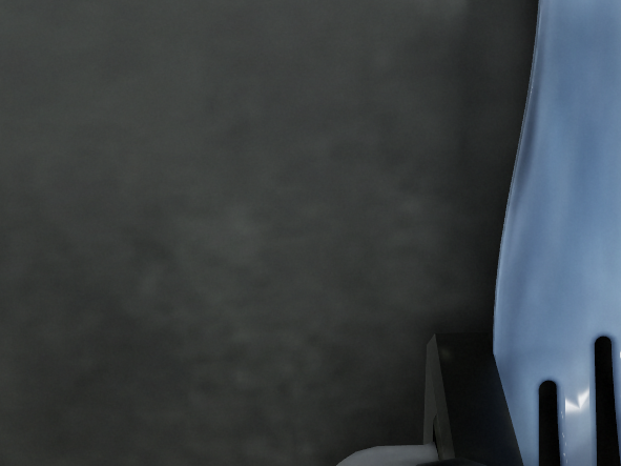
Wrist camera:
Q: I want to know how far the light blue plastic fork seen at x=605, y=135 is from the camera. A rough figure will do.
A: Roughly 0.15 meters.
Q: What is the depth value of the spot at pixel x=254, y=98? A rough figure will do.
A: Roughly 0.16 meters.
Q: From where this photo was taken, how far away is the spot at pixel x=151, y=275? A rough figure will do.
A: Roughly 0.17 meters.
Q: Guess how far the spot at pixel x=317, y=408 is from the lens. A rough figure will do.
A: Roughly 0.17 meters.
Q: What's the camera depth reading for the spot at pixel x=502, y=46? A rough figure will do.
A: Roughly 0.16 meters.
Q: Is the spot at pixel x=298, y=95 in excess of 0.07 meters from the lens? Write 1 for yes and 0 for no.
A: 1
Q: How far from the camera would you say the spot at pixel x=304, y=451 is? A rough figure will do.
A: Roughly 0.18 meters.
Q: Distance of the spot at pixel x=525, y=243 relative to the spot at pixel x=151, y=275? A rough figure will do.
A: Roughly 0.05 meters.
